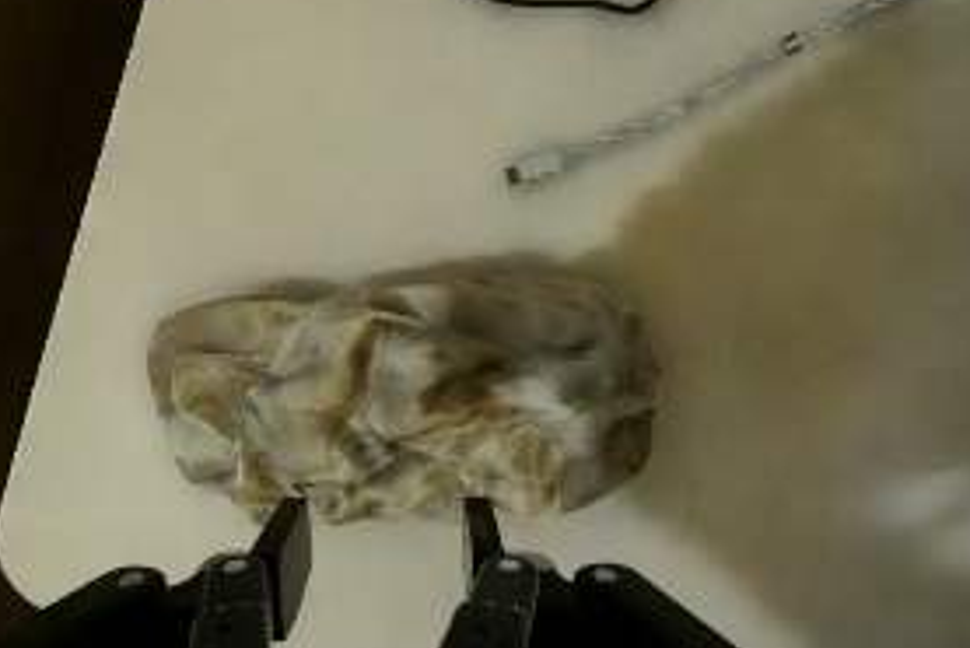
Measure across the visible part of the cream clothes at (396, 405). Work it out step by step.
Actual span ≈ 23.9 cm
Opposite edges: (161, 423), (654, 386)
Span in pixels = sqrt((654 - 161)^2 + (423 - 386)^2) = 494 px
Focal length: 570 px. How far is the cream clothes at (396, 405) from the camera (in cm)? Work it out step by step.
Depth = focal length * actual span / span in pixels = 570 * 23.9 / 494 = 27.6 cm
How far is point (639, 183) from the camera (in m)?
0.29
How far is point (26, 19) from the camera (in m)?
0.31
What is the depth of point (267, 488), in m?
0.28
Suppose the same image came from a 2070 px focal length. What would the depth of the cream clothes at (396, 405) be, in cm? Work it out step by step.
Depth = focal length * actual span / span in pixels = 2070 * 23.9 / 494 = 100.1 cm
